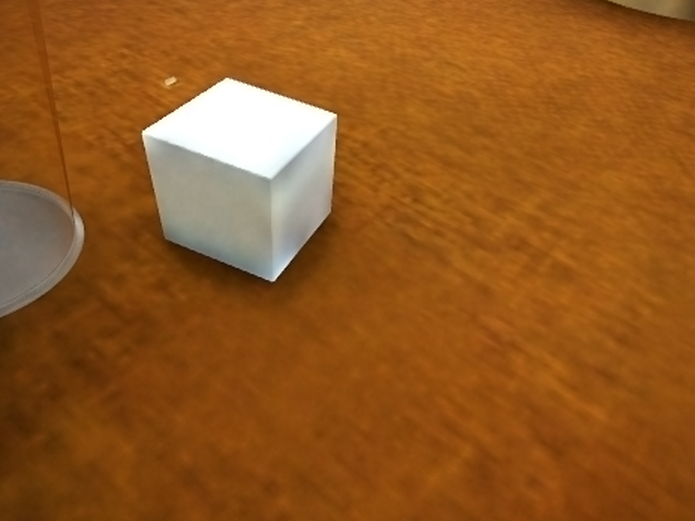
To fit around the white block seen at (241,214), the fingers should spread 3.7 cm.
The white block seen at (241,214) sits 9.1 cm from the camera.
